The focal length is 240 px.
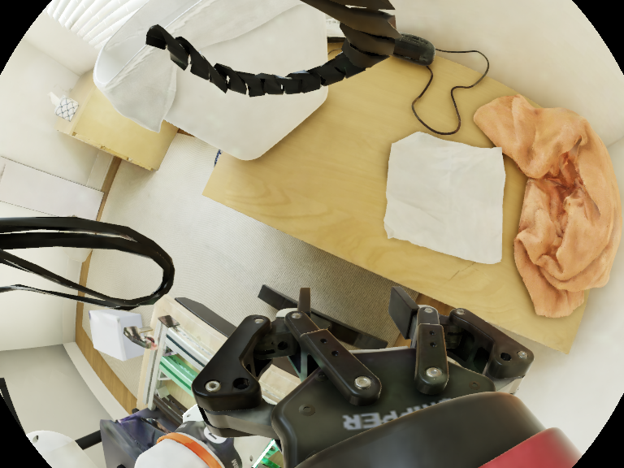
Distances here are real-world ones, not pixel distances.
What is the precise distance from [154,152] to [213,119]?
5.128 ft

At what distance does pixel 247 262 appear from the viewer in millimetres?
1206

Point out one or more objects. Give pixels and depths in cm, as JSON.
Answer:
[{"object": "orange towel", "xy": [581, 205], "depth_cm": 19.4}, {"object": "white paper towel", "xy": [458, 221], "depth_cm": 32.4}]

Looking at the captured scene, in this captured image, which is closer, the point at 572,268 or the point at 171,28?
the point at 171,28

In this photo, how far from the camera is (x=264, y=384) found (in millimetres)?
384

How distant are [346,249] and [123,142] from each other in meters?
1.561

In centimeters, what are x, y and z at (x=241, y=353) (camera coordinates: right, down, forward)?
(-2.7, 4.7, 8.4)

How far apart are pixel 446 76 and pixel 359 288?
2.989ft

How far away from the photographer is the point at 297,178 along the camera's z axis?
1.283 ft

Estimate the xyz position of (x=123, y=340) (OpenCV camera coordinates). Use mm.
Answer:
(-1229, 693, 1131)

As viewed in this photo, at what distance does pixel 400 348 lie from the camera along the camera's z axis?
0.092m

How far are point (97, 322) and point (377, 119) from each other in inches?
78.92

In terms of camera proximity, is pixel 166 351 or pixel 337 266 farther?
pixel 337 266

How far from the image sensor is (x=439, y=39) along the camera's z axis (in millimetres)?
354

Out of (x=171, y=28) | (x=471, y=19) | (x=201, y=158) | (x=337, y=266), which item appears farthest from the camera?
(x=201, y=158)

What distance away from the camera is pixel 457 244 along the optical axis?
320mm

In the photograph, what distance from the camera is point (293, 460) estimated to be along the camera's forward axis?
4.2 centimetres

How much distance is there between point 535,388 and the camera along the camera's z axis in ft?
1.012
